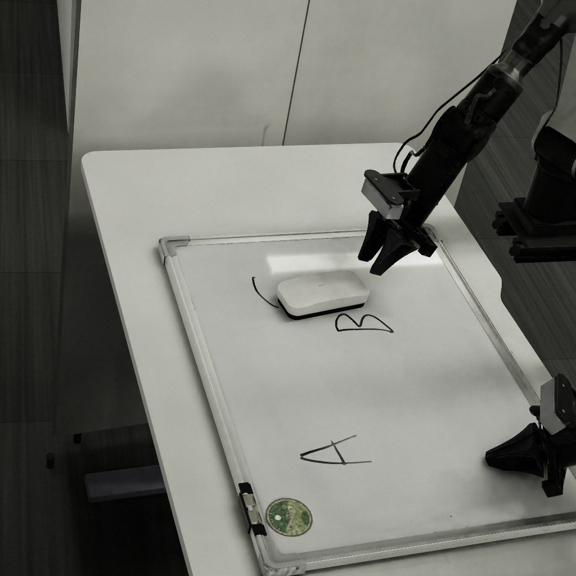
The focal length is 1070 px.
<question>Between the surface at column 149, row 477 and the white eraser at column 302, row 292, which is further from where the shot was taken?</question>
<answer>The surface at column 149, row 477.</answer>
<question>Which is more close to camera, the surface at column 274, row 109 or the surface at column 255, row 247?</question>
<answer>Should be the surface at column 255, row 247.</answer>
<question>The surface at column 150, row 356 closer than the surface at column 97, row 39?</question>
<answer>yes</answer>
<question>What distance separates the surface at column 537, row 310 from the camera? Roughly is fine.</question>
<answer>2.9 m from the camera.</answer>
<question>camera to the surface at column 556, row 163 distance pls
Roughly is fine.</question>
<answer>The camera is 1.7 m from the surface at column 556, row 163.</answer>
<question>Measure the white eraser at column 302, row 292 to the surface at column 537, row 310, straight line. Roughly is fine.</question>
<answer>Estimated: 1.5 m.</answer>
